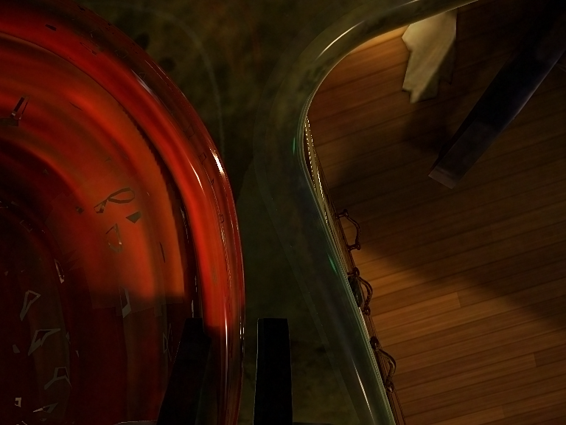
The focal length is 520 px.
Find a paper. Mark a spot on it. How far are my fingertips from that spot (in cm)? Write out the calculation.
Where the fingertips would meet: at (239, 351), depth ≈ 11.9 cm
Paper: at (438, 32), depth ≈ 108.6 cm
Ahead = object depth - fingertip depth = 108.6 - 11.9 = 96.7 cm
Right of the fingertips ≈ 33.8 cm
Down from the fingertips ≈ -41.2 cm
Total distance = √(ahead² + right² + down²) = √(96.7² + 33.8² + (-41.2)²) = 110.4 cm
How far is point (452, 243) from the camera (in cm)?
131.2
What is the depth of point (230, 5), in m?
0.21
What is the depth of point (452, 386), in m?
1.52
